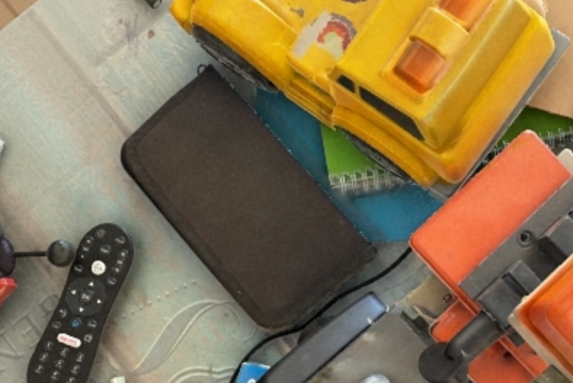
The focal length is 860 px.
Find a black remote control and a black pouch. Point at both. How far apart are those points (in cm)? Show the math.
Black remote control: at (98, 259), depth ≈ 65.0 cm
Black pouch: at (199, 147), depth ≈ 64.4 cm
Difference across the image ≈ 11.5 cm
Depth difference = 65.0 - 64.4 = 0.6 cm
Total distance = sqrt(difference across the image^2 + depth difference^2) = sqrt(11.5^2 + 0.6^2) = 11.5 cm
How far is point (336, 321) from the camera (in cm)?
58.3
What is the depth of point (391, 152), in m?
0.577
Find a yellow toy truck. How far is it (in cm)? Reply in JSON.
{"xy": [437, 92], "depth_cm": 51.9}
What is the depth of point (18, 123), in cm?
67.7
